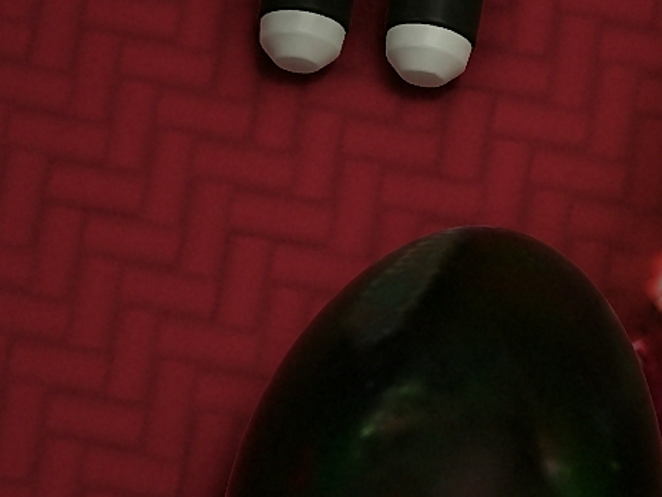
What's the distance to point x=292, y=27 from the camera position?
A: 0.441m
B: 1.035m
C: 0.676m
C
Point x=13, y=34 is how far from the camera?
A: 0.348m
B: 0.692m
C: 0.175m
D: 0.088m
B
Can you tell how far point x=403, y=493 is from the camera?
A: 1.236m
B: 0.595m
B
